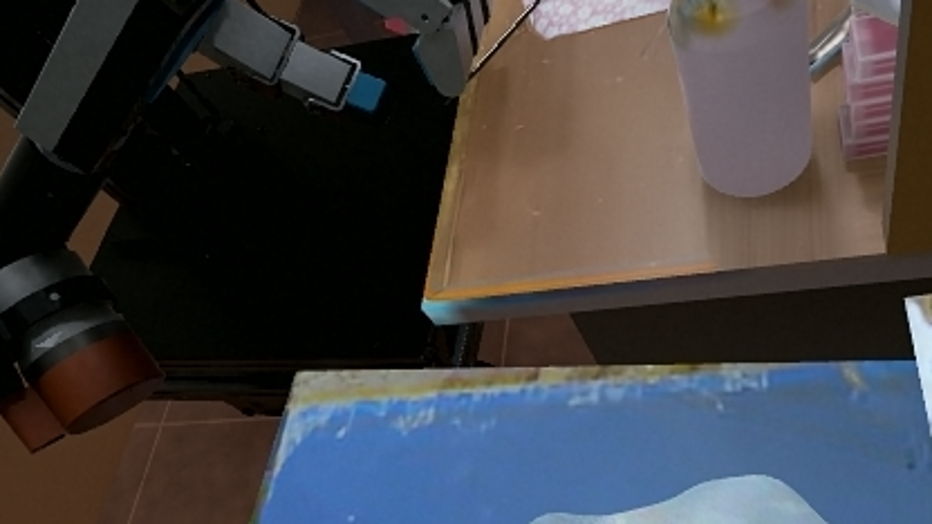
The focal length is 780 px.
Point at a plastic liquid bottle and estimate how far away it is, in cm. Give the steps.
Position in the image: (735, 99)
Opposite edges: (676, 70), (808, 66)
Apparent span = √((808 − 676)² + (70 − 66)²) = 132 px
Actual span ≈ 4.7 cm
Distance = focal length × actual span ÷ apparent span = 780 × 4.7 ÷ 132 = 27.8 cm
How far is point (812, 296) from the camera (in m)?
0.340
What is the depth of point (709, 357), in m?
0.398
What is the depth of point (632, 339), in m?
0.389
